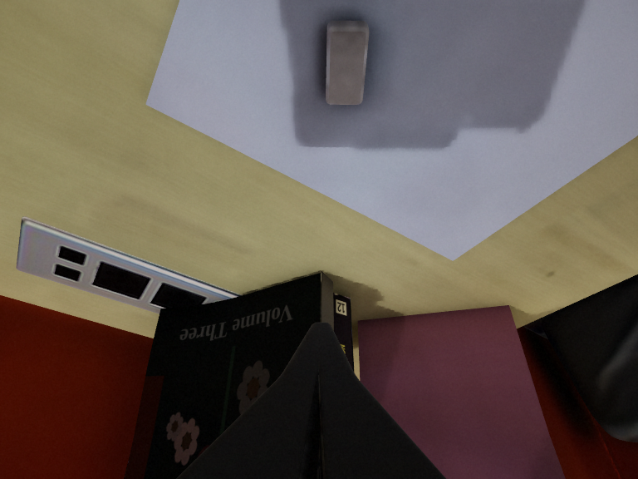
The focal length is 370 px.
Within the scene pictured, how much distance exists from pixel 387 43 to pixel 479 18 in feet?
0.12

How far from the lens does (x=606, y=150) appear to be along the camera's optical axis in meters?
0.20

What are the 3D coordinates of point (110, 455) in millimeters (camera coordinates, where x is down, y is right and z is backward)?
(177, -172, -301)

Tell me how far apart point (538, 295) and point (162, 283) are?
305 mm

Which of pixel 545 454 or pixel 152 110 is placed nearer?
pixel 152 110

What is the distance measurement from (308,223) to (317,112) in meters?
0.08

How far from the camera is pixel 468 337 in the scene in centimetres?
30.0

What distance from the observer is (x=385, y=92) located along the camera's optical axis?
0.17 meters

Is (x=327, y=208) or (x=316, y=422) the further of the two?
(x=327, y=208)

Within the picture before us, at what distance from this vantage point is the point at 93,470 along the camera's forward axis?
29.0 cm

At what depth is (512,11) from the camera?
149mm

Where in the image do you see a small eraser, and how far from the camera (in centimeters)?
(340, 38), 14.8 centimeters

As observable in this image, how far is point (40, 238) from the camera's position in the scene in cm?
25.4

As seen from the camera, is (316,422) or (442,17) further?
(442,17)

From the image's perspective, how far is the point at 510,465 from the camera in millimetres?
240

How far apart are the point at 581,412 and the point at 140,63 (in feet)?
3.47

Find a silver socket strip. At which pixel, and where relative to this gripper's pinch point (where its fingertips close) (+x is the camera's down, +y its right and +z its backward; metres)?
(36, 259), offset (-0.016, -0.210, -0.159)

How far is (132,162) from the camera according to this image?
20.9 centimetres

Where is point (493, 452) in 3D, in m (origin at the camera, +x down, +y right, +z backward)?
(0.143, 0.117, -0.247)
